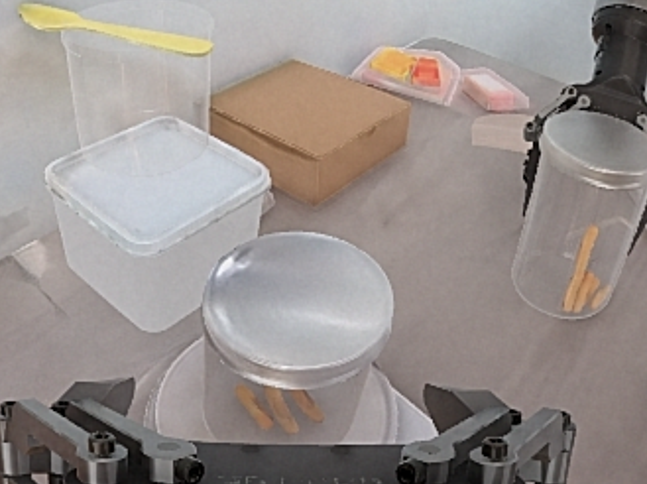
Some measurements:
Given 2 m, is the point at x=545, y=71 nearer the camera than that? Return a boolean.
true

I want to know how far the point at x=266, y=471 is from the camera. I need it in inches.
about 4.9 in

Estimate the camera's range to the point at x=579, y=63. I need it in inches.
about 32.9 in

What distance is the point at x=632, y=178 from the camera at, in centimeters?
about 40.0 cm

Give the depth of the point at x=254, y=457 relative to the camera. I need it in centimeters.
about 13.1 cm

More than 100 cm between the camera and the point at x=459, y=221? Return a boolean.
false

